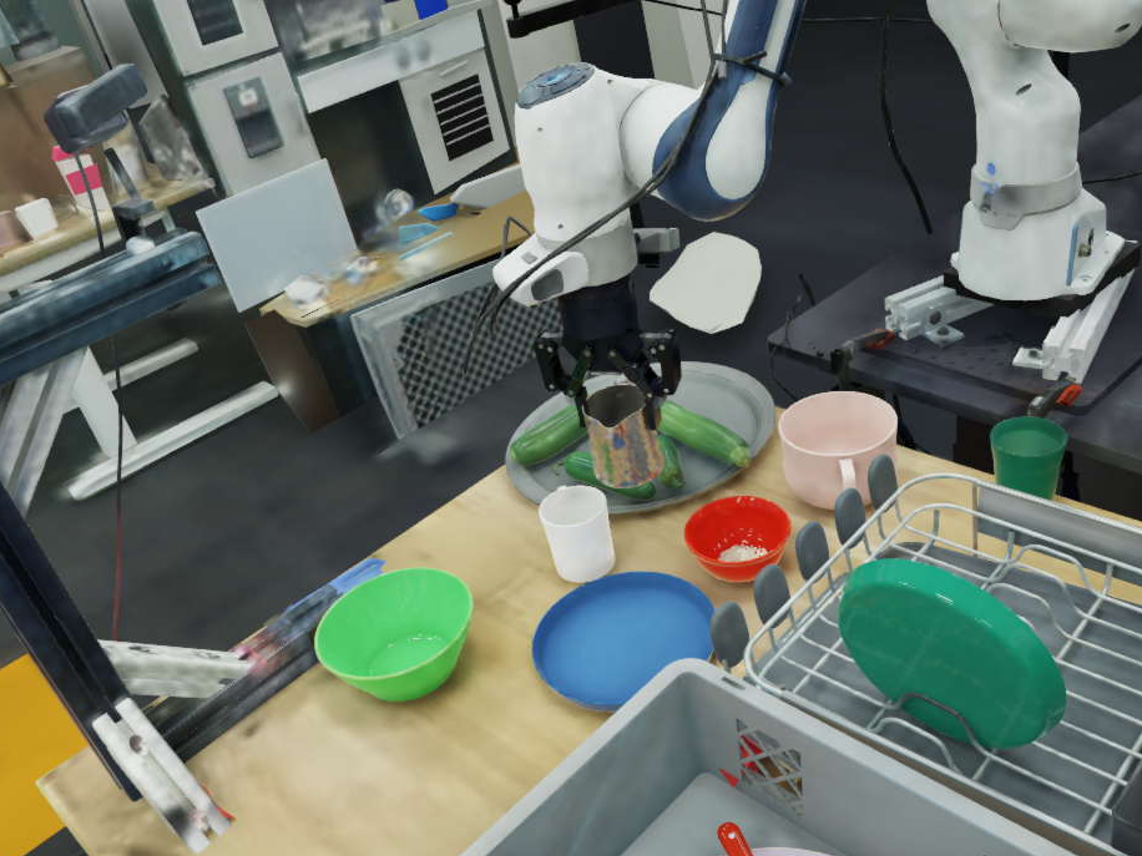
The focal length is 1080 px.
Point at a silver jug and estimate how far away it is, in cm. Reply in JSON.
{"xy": [637, 445], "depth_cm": 107.9}
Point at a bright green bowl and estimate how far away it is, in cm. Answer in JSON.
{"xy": [433, 608], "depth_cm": 111.4}
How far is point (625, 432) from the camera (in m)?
1.07
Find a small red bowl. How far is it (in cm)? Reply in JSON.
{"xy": [711, 527], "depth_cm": 115.3}
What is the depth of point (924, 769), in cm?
74.9
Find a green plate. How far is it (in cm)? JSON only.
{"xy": [951, 626], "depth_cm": 76.2}
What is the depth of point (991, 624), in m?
0.74
